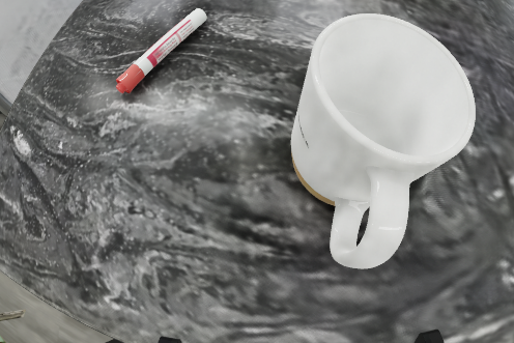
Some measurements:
is it lined up with point (335,191) within 0.02m or not
A) Yes B) No
-> B
is it lined up with the white mug within 0.031m or not
A) No B) Yes
-> A
is it lined up with point (233,108) within 0.04m or not
A) Yes B) No
-> B
is it lined up with point (318,25) within 0.05m or not
A) Yes B) No
-> B
How far past the fingertips, in the pointing direction, is the white mug?
A) 0.146m B) 0.276m
-> A
How far from the camera would you say point (318,25) is?
A) 0.068m B) 0.141m C) 0.613m D) 0.294m
-> D
